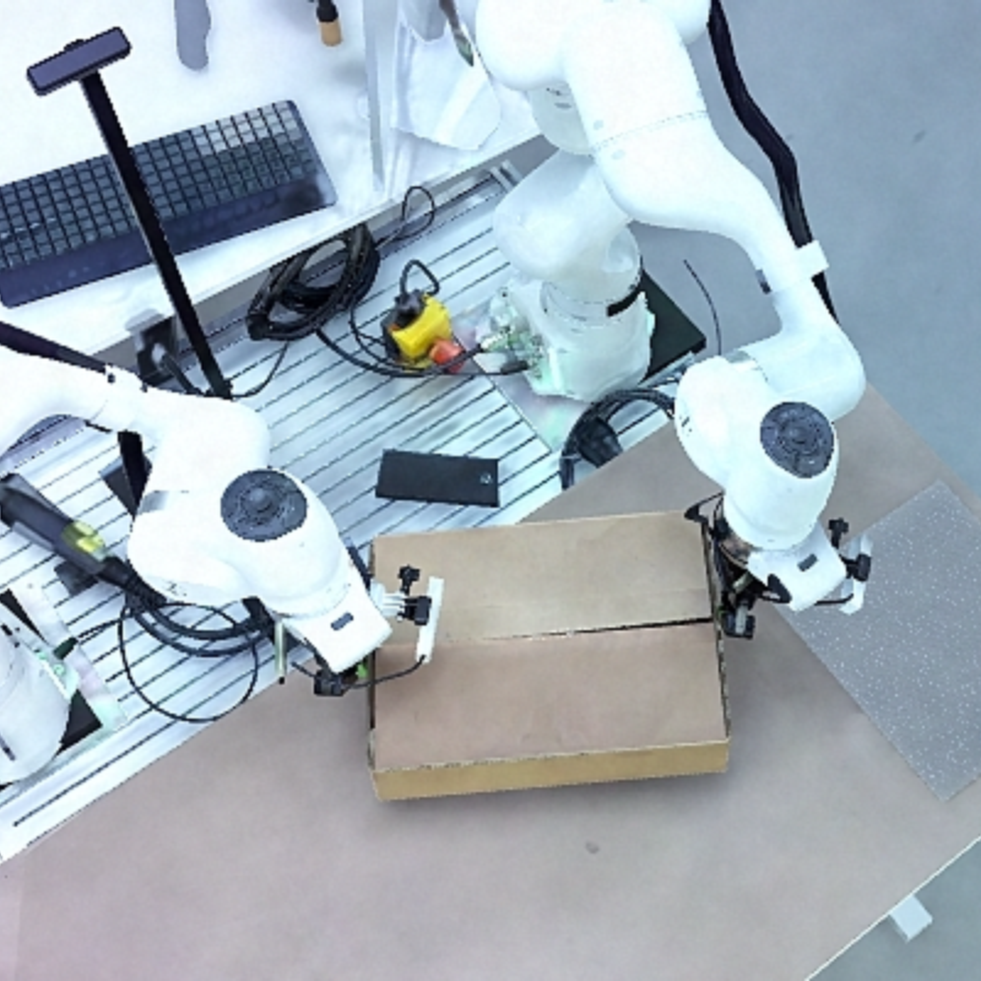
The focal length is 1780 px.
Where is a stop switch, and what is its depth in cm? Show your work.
Pixel: (432, 342)
Opposite edges: (387, 343), (448, 316)
Apparent span = √((448 - 387)² + (343 - 316)²) = 67 px
True span ≈ 8.4 cm
Depth = focal length × true span / apparent span = 1780 × 8.4 / 67 = 223.2 cm
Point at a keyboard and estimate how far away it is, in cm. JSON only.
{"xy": [214, 163], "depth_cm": 229.6}
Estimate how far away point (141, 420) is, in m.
1.555
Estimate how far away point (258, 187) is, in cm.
228.2
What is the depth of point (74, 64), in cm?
153.7
